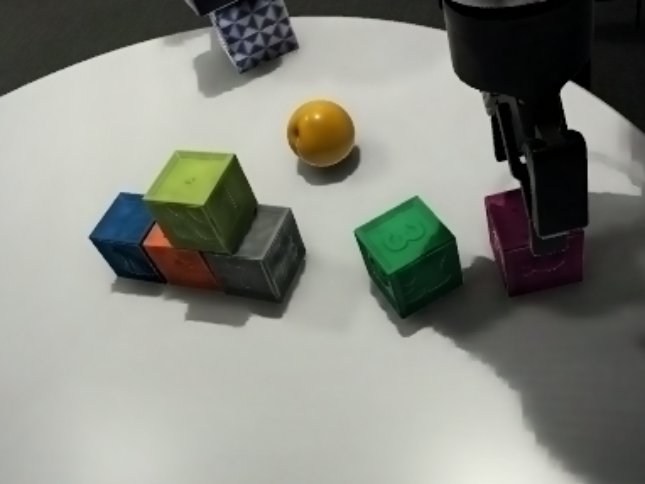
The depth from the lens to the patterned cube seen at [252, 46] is 77.2 cm.
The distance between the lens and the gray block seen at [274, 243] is 53.7 cm.
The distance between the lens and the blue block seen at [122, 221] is 59.3 cm.
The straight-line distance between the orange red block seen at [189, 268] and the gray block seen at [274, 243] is 8.3 cm.
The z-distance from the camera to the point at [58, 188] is 74.0 cm.
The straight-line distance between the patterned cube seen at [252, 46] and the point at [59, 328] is 36.4 cm.
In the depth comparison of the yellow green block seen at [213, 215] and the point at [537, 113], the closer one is the point at [537, 113].
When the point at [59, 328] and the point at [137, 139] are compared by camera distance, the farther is the point at [137, 139].
